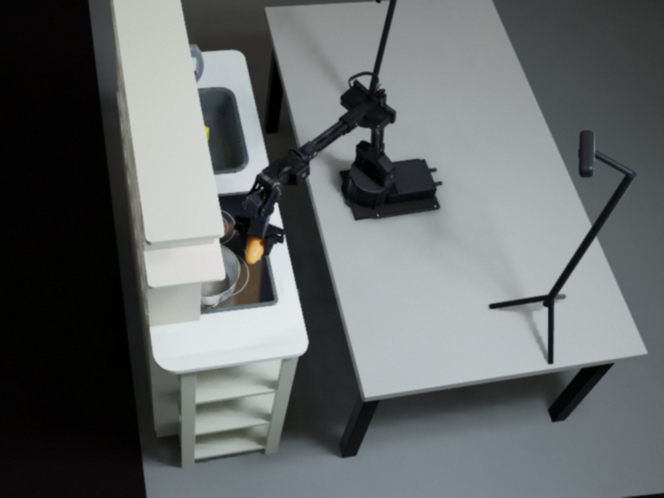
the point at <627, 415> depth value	2.39m
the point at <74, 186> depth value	2.54m
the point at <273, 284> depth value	1.81m
